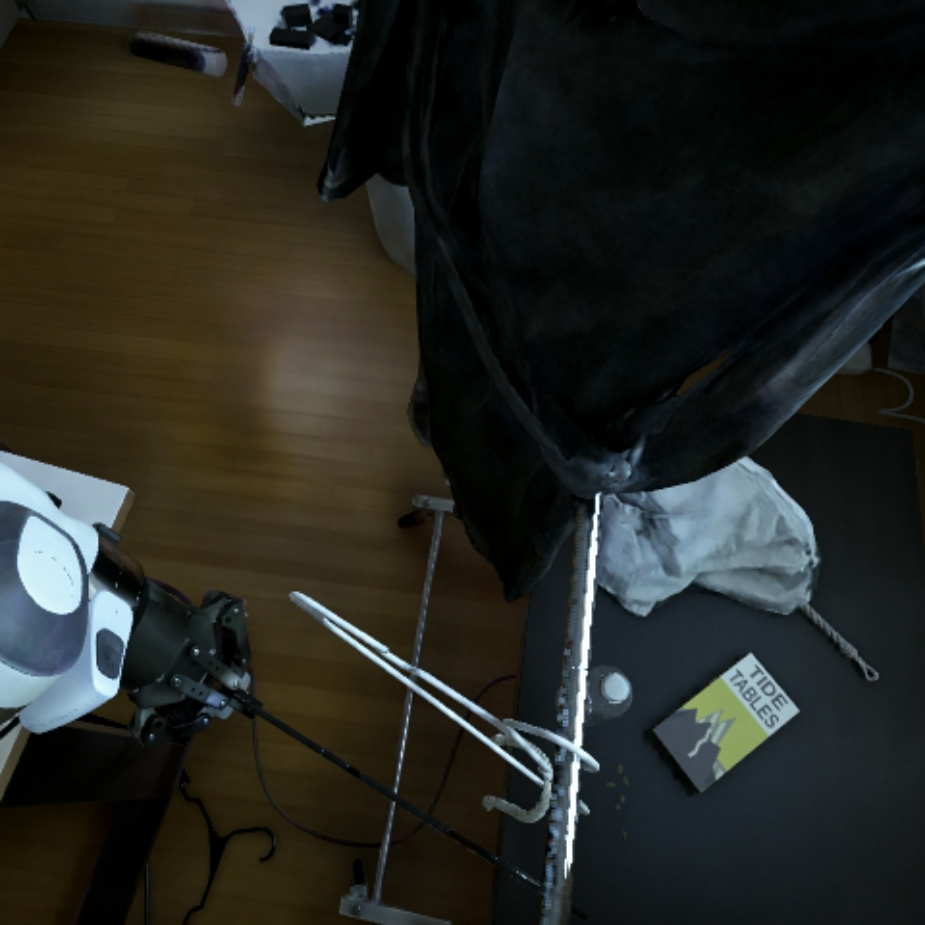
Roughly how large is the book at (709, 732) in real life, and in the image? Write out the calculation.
Actual span ≈ 17.9 cm
Edges: (672, 763), (774, 681)
Span in pixels = sqrt((774 - 672)^2 + (763 - 681)^2) = 131 px
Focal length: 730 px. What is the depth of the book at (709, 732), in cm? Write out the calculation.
Distance = focal length * actual span / span in pixels = 730 * 17.9 / 131 = 99.7 cm
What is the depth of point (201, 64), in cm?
203.1
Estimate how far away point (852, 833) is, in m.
0.920
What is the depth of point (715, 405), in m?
0.531
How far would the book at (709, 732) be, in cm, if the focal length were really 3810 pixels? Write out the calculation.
Distance = focal length * actual span / span in pixels = 3810 * 17.9 / 131 = 520.6 cm
